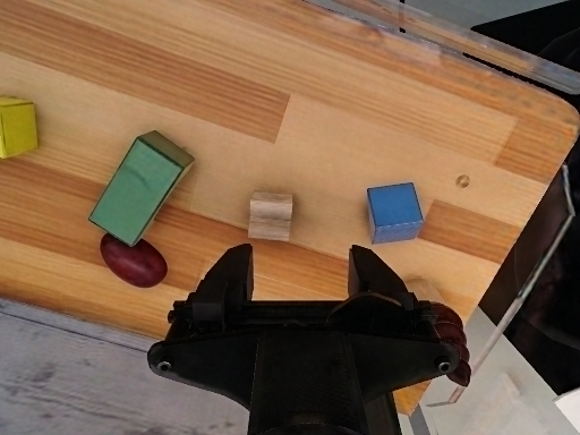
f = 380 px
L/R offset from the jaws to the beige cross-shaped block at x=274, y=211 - 14 millimeters to the left
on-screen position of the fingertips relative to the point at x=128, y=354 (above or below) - Above
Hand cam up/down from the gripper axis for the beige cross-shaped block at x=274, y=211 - Up
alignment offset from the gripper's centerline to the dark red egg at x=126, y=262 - 111 millimeters to the left and 28 millimeters down
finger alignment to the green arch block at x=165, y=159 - 73 millimeters to the left and 42 millimeters up
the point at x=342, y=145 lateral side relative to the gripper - Right
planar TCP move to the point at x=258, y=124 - 24 millimeters to the left and 57 millimeters up
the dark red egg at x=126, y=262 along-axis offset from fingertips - 53 millimeters
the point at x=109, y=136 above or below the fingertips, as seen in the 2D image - Above
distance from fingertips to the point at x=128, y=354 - 159 millimeters
